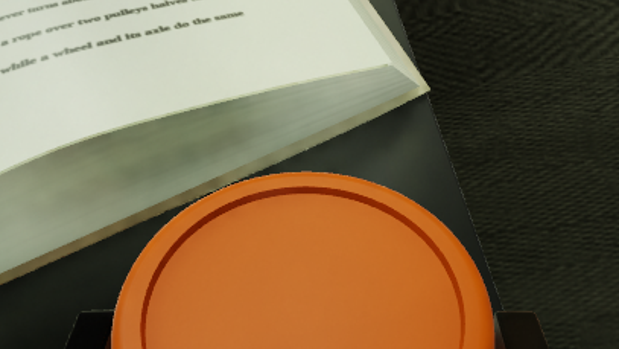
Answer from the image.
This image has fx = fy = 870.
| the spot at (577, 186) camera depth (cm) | 113.0 |
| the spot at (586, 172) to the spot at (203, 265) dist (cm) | 107.8 |
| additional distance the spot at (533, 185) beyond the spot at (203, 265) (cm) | 100.1 |
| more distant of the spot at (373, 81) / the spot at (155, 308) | spot at (373, 81) |
